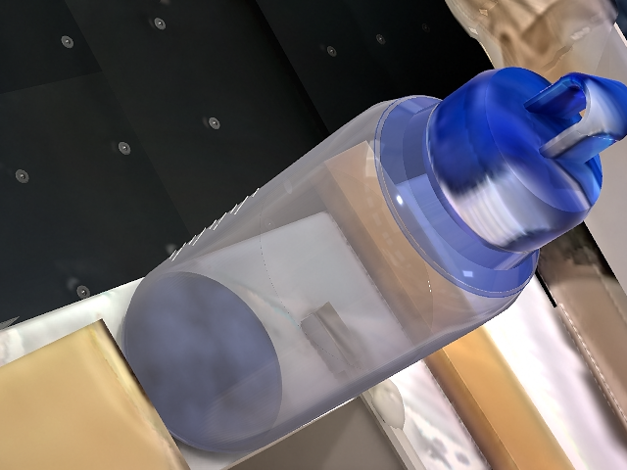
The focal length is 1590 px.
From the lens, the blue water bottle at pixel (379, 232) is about 61.7 centimeters away.
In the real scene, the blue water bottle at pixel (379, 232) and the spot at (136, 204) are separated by 35.4 centimeters, point to point.
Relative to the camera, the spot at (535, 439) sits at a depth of 88.8 centimeters.
